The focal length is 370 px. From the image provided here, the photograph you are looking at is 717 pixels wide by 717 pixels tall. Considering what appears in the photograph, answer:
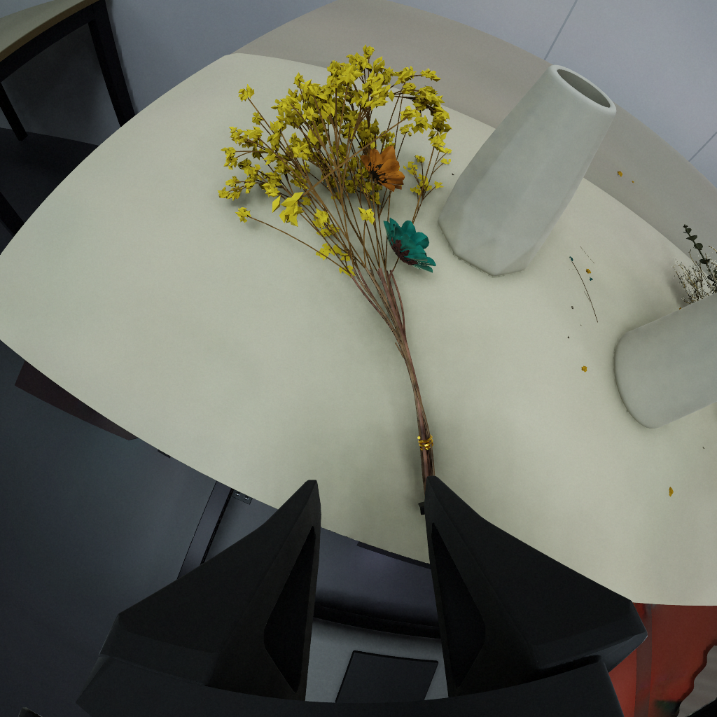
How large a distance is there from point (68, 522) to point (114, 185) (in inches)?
40.33

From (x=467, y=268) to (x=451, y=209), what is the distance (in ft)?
0.135

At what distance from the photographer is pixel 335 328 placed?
0.207 m

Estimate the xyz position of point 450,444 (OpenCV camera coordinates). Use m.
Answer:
(0.051, 0.047, 0.194)

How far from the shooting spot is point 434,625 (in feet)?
2.684

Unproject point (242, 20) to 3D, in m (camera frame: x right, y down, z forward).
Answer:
(-0.285, -0.831, 0.603)

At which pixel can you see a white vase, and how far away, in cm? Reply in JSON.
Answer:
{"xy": [528, 159], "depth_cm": 15.8}

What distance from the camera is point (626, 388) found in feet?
0.707

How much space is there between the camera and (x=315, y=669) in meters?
0.578

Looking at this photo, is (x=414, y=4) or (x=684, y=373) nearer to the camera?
(x=684, y=373)

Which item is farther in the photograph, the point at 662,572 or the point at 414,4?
the point at 414,4

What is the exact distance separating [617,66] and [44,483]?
1734 millimetres

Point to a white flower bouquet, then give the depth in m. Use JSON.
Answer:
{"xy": [698, 246], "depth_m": 0.241}

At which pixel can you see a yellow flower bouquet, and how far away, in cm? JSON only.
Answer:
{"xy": [412, 245], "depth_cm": 18.1}

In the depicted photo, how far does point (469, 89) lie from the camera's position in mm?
337

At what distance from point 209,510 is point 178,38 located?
1.257 meters

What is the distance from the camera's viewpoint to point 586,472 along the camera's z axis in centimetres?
20.0

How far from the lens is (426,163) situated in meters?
0.269

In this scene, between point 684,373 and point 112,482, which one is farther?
point 112,482

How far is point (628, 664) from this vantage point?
30.98 inches
